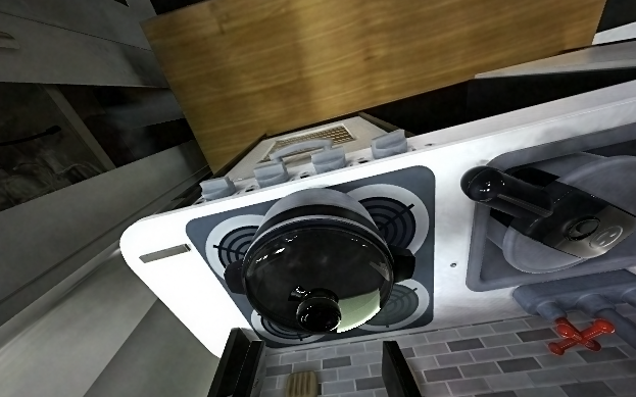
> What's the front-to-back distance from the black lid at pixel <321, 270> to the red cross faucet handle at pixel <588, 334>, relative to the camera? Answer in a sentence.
It's 77mm farther away.
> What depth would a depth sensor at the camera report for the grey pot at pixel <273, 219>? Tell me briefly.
Close to 152mm.
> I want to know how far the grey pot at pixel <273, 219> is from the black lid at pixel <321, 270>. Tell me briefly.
Roughly 51mm in a straight line.
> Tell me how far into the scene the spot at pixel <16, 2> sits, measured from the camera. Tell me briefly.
Roughly 385mm from the viewpoint.
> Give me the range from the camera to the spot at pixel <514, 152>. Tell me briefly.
Approximately 178mm.
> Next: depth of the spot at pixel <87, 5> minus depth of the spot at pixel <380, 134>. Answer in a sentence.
It's 166mm deeper.
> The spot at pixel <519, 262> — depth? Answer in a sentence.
It's roughly 212mm from the lens.
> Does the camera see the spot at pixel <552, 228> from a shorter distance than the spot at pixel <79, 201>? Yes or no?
yes
